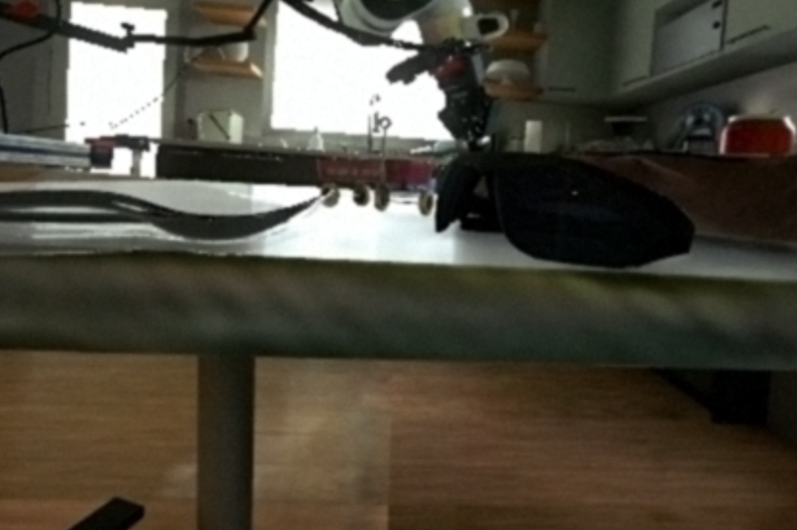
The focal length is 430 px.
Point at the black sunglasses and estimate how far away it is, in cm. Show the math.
Pixel: (544, 208)
Edge pixels: (440, 180), (691, 242)
Span in pixels = √((691 − 440)² + (242 − 180)²) = 259 px
True span ≈ 10.9 cm
Distance from the camera = focal length × true span / span in pixels = 430 × 10.9 / 259 = 18.1 cm
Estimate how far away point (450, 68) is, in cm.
64.8
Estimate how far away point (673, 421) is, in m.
1.467
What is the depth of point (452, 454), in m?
1.217
